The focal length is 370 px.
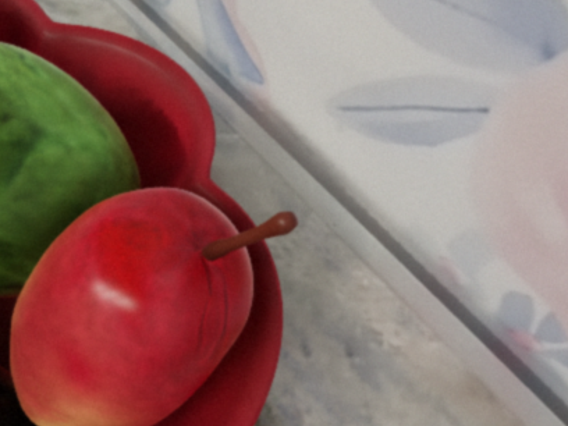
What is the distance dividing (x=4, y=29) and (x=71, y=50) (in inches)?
1.19

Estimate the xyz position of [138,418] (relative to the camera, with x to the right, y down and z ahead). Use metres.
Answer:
(-0.030, 0.042, 0.079)

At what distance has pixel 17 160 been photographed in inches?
3.59

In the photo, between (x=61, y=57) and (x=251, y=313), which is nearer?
(x=251, y=313)

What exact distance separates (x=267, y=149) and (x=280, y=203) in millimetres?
34

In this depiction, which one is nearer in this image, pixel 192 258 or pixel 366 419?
pixel 192 258

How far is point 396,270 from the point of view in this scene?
0.175 metres

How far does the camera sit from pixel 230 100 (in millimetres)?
211

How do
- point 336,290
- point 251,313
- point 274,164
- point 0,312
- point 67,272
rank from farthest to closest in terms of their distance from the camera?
1. point 274,164
2. point 336,290
3. point 0,312
4. point 251,313
5. point 67,272

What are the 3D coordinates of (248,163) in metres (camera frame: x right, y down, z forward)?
(-0.017, -0.025, 0.190)

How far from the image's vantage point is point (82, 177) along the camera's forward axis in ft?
0.327

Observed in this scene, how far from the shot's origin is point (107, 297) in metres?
0.067

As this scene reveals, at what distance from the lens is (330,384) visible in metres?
0.143

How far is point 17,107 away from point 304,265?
11.4 cm

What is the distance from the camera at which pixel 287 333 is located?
0.491 ft

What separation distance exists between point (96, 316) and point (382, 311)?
12.4cm

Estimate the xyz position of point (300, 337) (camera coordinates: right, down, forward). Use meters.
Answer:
(0.007, 0.050, 0.150)

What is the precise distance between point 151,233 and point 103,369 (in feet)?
0.083

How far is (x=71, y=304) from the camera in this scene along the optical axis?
6.9 centimetres

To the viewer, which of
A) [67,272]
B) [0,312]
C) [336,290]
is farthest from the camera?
[336,290]

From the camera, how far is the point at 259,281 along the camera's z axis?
0.105 metres

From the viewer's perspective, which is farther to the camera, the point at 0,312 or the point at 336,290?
the point at 336,290

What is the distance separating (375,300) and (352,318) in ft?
0.047
